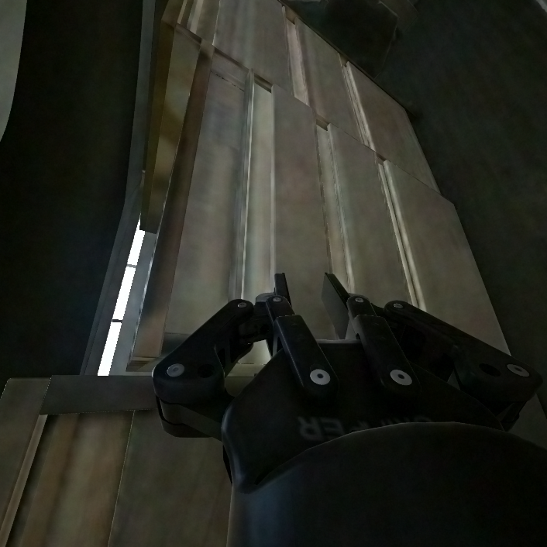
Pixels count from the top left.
What's the camera depth reading for point (108, 412)?
It's 14.7 centimeters away.

Point (492, 189) closer than point (380, 267)?
No.

Say the depth of point (24, 544).
About 10.6 centimeters.

Need depth of point (261, 412) from the camera.
6.7 centimeters.

Along the optical axis, what's the offset from point (330, 518) to point (415, 146)?
Approximately 65.8 centimeters.

